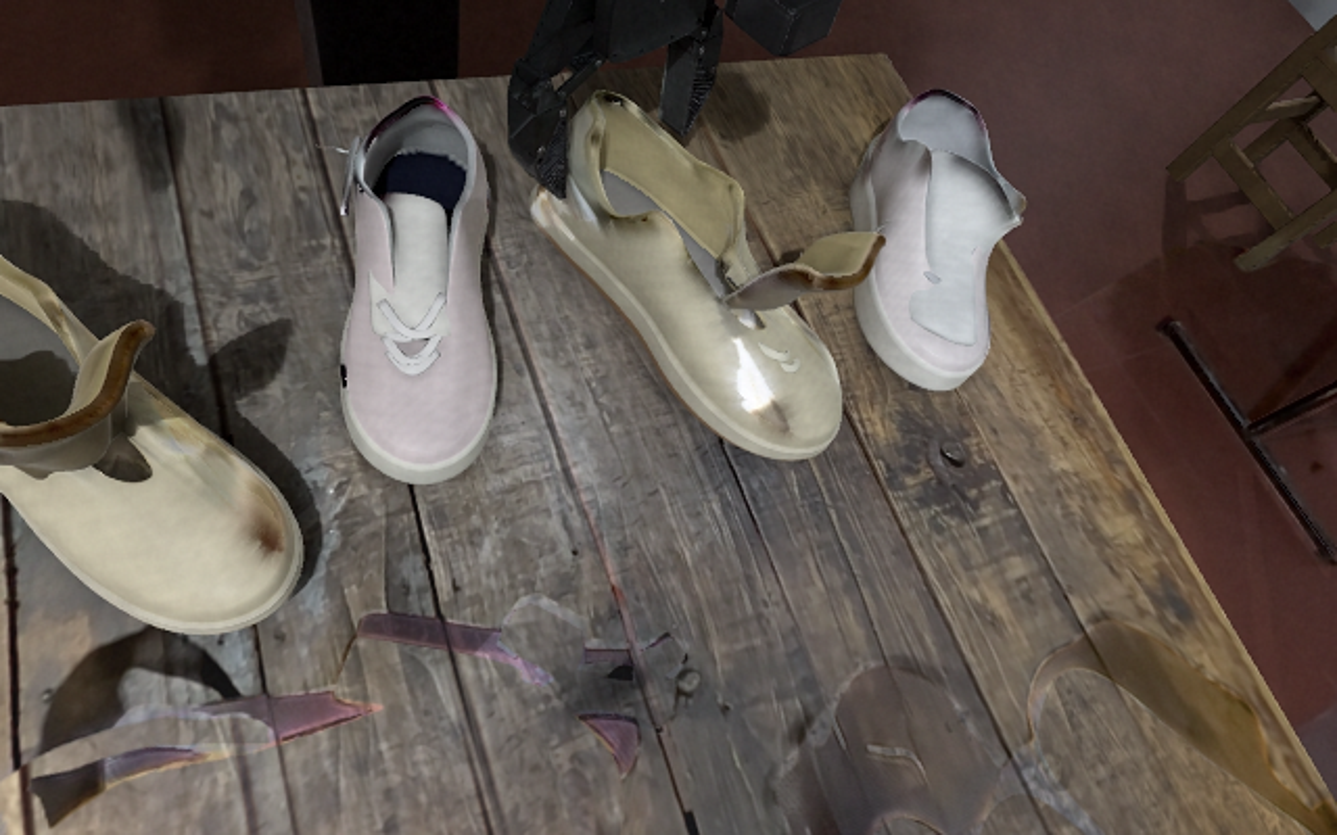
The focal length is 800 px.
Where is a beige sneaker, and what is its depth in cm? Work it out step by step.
Location: (631, 176)
Endpoints: (530, 192), (827, 349)
Span in pixels = sqrt((827 - 530)^2 + (349 - 192)^2) = 336 px
Real span: about 23.9 cm
Depth = focal length * real span / span in pixels = 800 * 23.9 / 336 = 56.9 cm
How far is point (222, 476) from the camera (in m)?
0.397
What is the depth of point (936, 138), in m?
0.685
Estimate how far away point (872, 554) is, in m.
0.542
